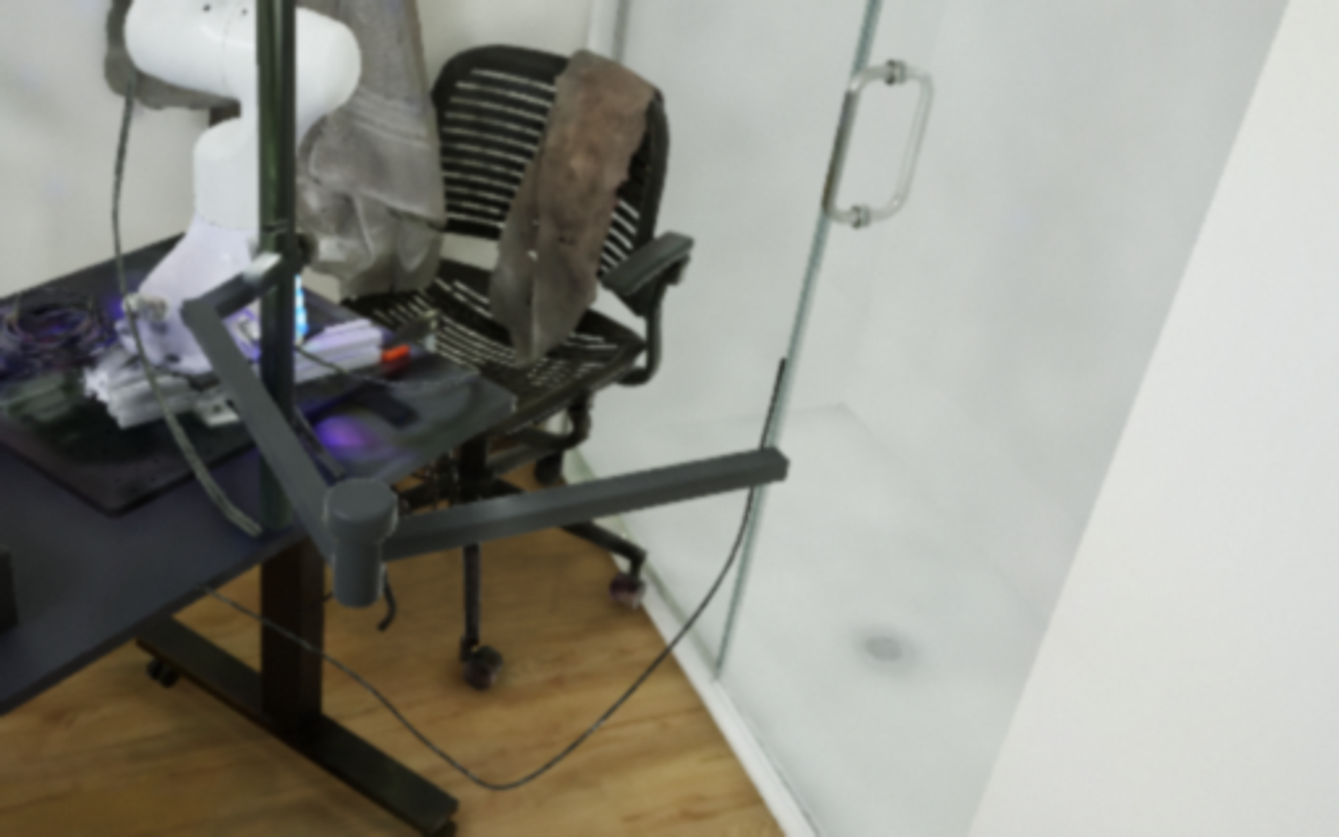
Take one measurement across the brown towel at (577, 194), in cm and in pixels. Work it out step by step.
Actual span ≈ 52.8 cm
Endpoints: (516, 368), (623, 65)
Apparent span = √((623 − 516)² + (368 − 65)²) = 321 px
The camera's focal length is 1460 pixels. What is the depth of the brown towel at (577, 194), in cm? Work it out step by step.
Distance from the camera = focal length × actual span ÷ apparent span = 1460 × 52.8 ÷ 321 = 240.1 cm
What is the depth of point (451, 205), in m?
2.53
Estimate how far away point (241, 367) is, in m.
1.23
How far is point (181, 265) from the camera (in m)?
1.66
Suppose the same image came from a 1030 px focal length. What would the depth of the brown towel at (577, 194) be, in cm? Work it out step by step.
Distance from the camera = focal length × actual span ÷ apparent span = 1030 × 52.8 ÷ 321 = 169.4 cm
